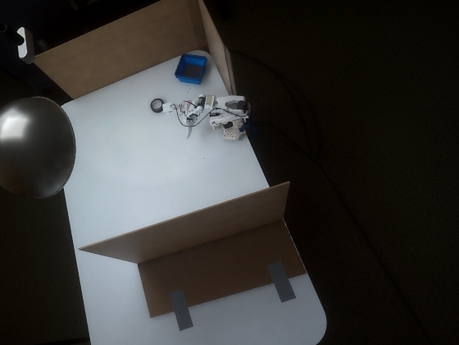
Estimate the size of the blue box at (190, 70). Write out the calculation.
Physical span ≈ 11.9 cm
Endpoints: (188, 82), (193, 55)
Span in the image = sqrt((193 - 188)^2 + (82 - 55)^2) = 27 px
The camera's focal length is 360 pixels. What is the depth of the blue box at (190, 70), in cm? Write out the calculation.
Depth = focal length * physical span / span in the image = 360 * 11.9 / 27 = 158.7 cm
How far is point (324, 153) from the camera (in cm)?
202.9
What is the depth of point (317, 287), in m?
1.796
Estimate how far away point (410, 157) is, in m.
1.915
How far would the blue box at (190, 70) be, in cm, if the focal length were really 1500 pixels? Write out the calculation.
Depth = focal length * physical span / span in the image = 1500 * 11.9 / 27 = 661.1 cm
